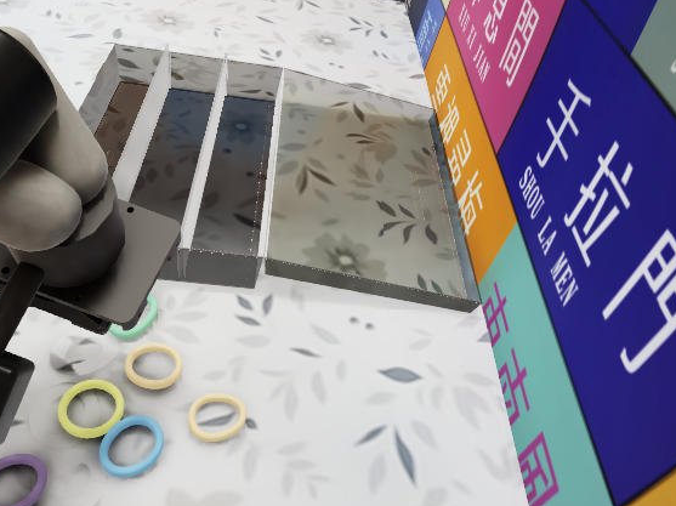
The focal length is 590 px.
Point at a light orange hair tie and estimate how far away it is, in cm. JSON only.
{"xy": [134, 375], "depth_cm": 43.0}
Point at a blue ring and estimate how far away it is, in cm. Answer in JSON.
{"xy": [108, 468], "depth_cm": 38.1}
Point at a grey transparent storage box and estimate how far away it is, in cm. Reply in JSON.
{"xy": [345, 166], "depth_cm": 63.1}
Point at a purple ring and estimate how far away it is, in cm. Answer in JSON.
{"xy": [37, 493], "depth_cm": 36.5}
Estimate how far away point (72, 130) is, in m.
0.27
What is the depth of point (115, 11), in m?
0.83
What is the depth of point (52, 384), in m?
0.42
